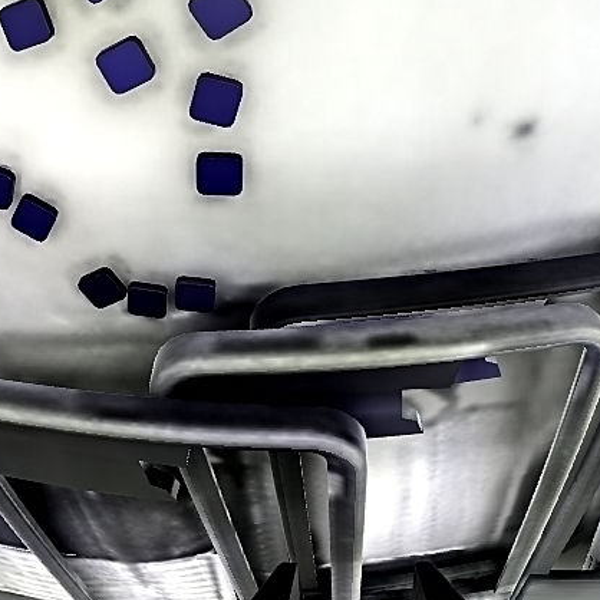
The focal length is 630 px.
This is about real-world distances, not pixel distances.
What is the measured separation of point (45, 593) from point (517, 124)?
19.7cm

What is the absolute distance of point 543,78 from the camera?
0.088 metres

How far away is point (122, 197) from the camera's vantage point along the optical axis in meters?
0.099

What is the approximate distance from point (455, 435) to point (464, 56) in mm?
95

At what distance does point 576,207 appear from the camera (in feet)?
0.344

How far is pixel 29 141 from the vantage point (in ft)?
0.299

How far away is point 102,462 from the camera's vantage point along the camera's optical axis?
11.0cm

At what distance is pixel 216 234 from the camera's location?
0.104m

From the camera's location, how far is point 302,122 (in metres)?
0.091

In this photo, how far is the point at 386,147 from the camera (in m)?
0.095

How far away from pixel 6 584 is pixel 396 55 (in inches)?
7.89

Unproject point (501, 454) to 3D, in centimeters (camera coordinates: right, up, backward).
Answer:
(5.1, -4.2, -15.7)

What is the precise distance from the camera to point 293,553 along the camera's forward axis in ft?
0.550

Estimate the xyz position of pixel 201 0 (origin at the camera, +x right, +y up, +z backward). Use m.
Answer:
(-0.014, 0.039, -0.075)

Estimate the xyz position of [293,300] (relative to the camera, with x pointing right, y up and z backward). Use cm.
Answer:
(-0.1, 0.0, -10.8)
